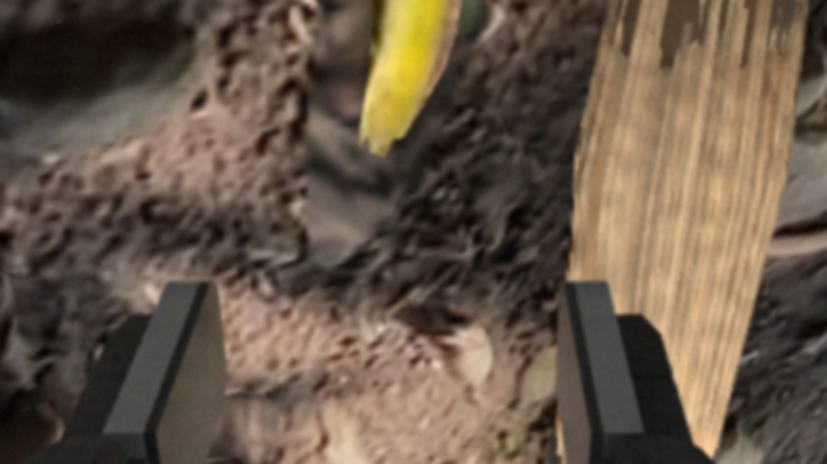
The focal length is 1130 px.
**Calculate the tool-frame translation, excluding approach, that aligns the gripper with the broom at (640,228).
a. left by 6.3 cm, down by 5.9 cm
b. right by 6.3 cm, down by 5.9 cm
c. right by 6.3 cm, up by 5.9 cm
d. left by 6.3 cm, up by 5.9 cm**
b

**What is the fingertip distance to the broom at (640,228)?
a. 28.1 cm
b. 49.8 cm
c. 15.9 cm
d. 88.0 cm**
c

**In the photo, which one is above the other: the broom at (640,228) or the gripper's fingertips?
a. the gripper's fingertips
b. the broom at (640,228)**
b

